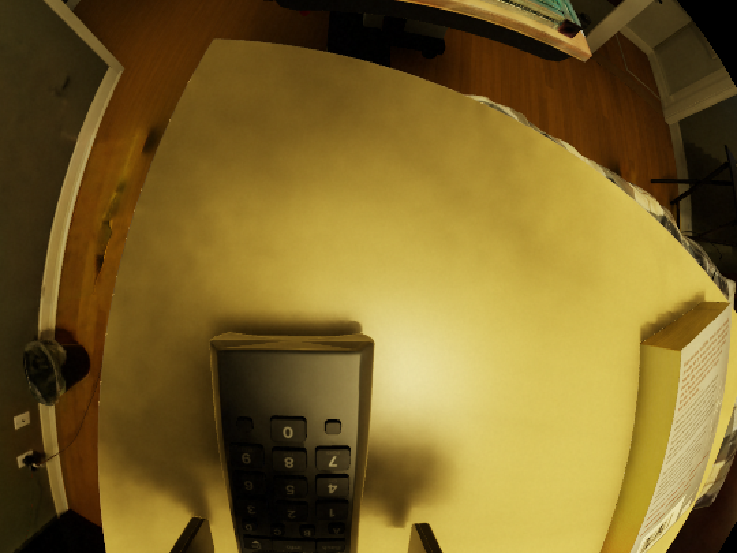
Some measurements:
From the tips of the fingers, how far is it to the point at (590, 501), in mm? Something like 166 mm.
